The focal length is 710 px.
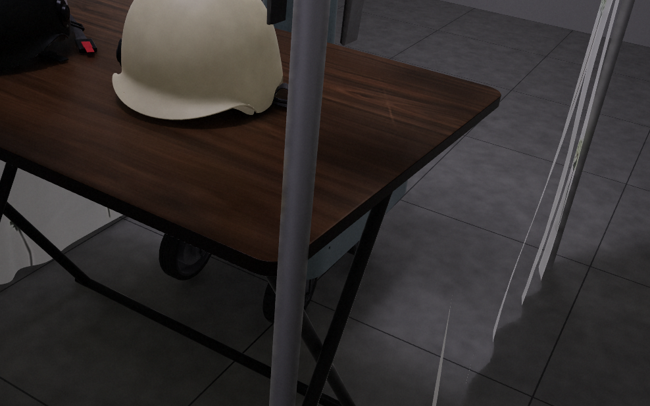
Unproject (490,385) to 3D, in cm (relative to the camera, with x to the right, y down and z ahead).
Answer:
(36.9, 40.8, 157.9)

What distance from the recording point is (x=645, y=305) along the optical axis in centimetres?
187.9

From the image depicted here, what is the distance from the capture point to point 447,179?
2.397 meters

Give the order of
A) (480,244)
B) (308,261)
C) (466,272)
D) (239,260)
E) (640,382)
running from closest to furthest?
(239,260), (308,261), (640,382), (466,272), (480,244)

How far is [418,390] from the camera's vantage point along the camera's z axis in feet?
5.074

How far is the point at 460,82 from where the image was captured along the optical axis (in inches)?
43.42

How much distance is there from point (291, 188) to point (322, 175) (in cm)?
26.9

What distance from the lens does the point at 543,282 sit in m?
1.932

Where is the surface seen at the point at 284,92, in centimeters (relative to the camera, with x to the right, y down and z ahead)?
(-5.8, -15.8, 101.0)

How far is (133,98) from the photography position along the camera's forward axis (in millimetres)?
900

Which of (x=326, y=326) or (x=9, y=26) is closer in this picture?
(x=9, y=26)

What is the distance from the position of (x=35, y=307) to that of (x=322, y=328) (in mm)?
679

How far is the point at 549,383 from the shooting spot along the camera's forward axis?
62.96 inches

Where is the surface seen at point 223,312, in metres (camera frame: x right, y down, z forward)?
(-0.246, 0.265, 1.714)

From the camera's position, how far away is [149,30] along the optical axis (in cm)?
86.9

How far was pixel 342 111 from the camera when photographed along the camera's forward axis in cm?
96.9

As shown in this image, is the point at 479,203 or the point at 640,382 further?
the point at 479,203

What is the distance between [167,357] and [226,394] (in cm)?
17.3

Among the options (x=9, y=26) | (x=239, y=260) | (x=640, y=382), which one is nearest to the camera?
(x=239, y=260)

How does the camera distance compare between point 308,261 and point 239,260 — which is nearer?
point 239,260

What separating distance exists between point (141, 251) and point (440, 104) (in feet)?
3.717

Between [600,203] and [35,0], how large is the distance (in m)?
1.911

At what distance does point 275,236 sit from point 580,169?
1336 mm
